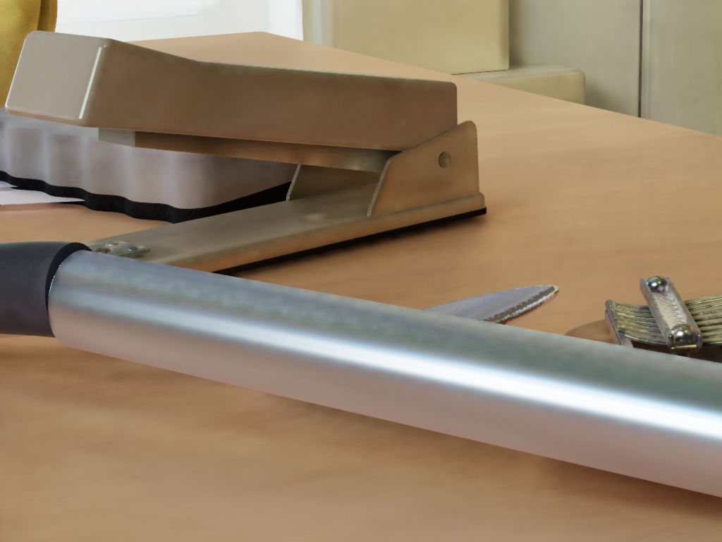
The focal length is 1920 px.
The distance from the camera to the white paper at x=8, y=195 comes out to 57.0 cm.
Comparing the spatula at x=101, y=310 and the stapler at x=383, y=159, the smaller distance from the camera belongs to the spatula.
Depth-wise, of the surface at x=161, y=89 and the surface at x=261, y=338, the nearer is the surface at x=261, y=338.
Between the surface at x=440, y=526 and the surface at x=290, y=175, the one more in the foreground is the surface at x=440, y=526.
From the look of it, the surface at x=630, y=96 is 116.4 cm from the camera.
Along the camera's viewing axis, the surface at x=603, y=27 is 114.5 cm out.
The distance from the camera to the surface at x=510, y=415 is 31.4 cm.
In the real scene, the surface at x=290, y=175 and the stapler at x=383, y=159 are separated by 4.3 cm, point to point.
